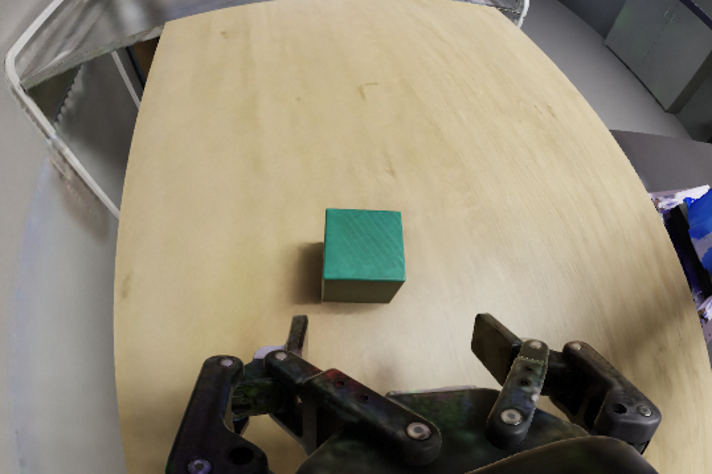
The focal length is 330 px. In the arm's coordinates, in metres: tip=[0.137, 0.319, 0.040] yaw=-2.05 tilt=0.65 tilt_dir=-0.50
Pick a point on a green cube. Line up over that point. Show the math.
Green cube: at (355, 252)
Where the gripper would land: (371, 342)
Offset right in the picture ≈ -0.016 m
Offset up in the picture ≈ 0.048 m
Picture right, in the arm's axes = (cos(yaw), sin(yaw)) = (cos(-2.05), sin(-2.05)) = (-0.461, -0.887)
Picture up, in the arm's axes = (-sin(yaw), cos(yaw)) = (0.887, -0.461)
Move = offset right · picture right + offset up · picture up = -0.016 · (-0.461, -0.887) + 0.048 · (0.887, -0.461) = (0.050, -0.008) m
Goal = tip + move = (0.137, 0.319) + (0.050, -0.008) = (0.187, 0.311) m
Length of the move = √(0.050² + (-0.008)²) = 0.051 m
Lined up before moving (within 0.02 m)? 0.051 ≥ 0.02, so no
